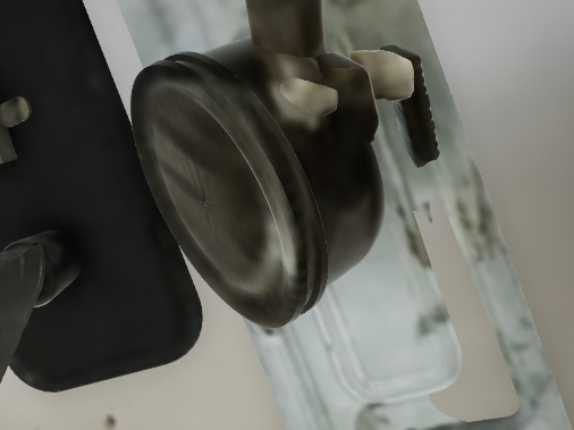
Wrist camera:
- gripper-frame offset to the surface at 535,426: Right by 69 millimetres, down by 77 millimetres and forward by 64 millimetres
- hand lateral shift for the surface at 273,209: Left by 6 millimetres
- the surface at 23,213 distance from viewpoint: 248 millimetres
- required lateral move for the surface at 23,213: Left
- approach-axis distance from the fingertips to the surface at 273,209: 26 millimetres
